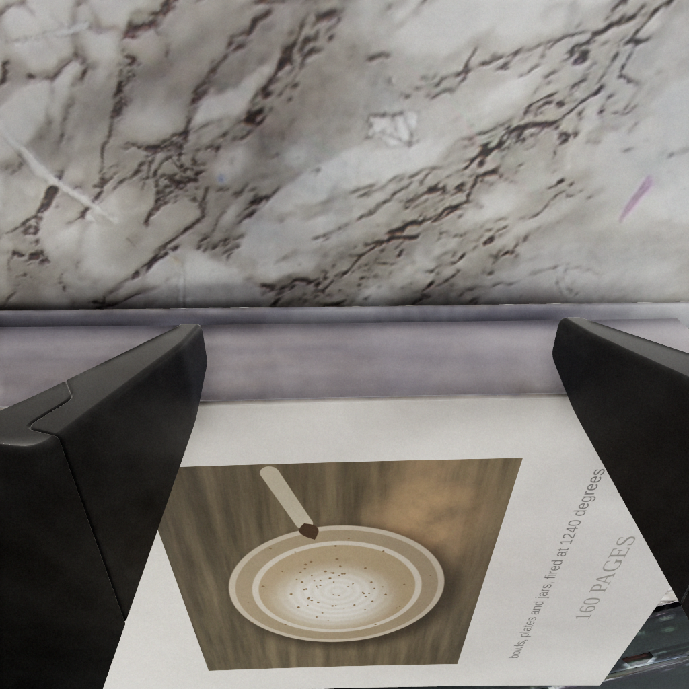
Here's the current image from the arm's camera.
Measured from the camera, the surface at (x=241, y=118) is 4.5 inches away.
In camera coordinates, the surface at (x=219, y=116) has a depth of 4.4 inches.
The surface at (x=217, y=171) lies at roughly 4.7 inches from the camera.
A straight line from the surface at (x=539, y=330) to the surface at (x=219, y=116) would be 4.0 inches long.
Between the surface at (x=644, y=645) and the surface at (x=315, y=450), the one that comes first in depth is the surface at (x=315, y=450).
